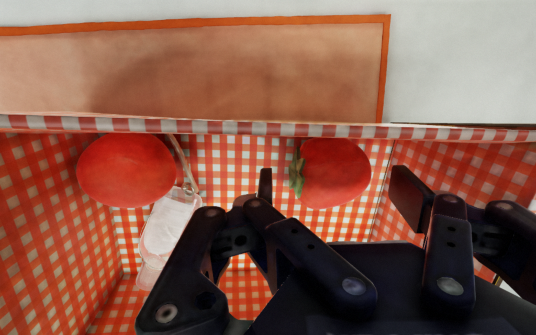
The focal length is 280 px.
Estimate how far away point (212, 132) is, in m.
0.101
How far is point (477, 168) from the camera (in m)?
0.151
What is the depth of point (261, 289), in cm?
23.2
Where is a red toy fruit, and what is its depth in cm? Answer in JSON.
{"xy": [327, 174], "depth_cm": 15.7}
